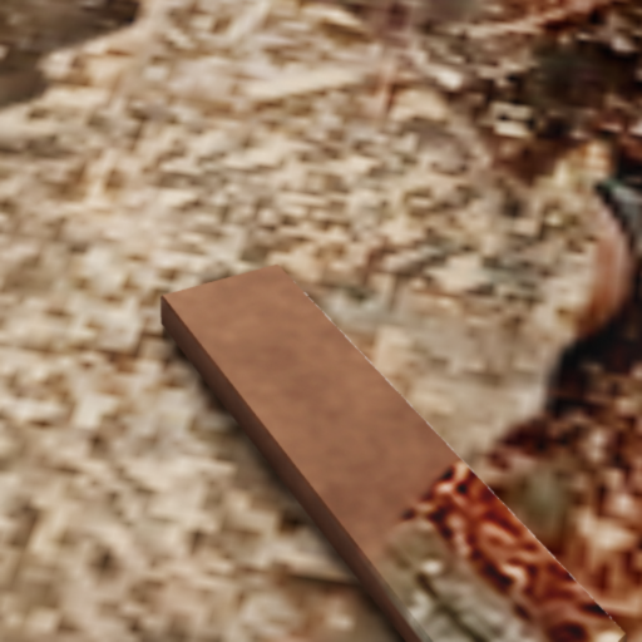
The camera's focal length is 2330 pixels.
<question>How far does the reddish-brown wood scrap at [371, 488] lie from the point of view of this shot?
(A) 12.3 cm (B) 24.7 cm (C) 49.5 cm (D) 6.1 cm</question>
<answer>C</answer>
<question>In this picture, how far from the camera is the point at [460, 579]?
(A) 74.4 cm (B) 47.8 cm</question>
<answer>B</answer>
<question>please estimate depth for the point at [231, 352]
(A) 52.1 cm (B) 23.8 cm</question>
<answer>A</answer>
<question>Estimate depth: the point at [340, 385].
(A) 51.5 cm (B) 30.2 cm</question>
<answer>A</answer>
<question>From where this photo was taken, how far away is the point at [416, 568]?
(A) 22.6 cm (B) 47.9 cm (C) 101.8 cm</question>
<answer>B</answer>
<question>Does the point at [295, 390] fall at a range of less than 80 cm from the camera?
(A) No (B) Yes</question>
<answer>B</answer>
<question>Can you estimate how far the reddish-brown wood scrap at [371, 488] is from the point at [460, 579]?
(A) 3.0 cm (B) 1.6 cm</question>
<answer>A</answer>
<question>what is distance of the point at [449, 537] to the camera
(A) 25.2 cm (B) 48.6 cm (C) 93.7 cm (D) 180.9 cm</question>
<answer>B</answer>
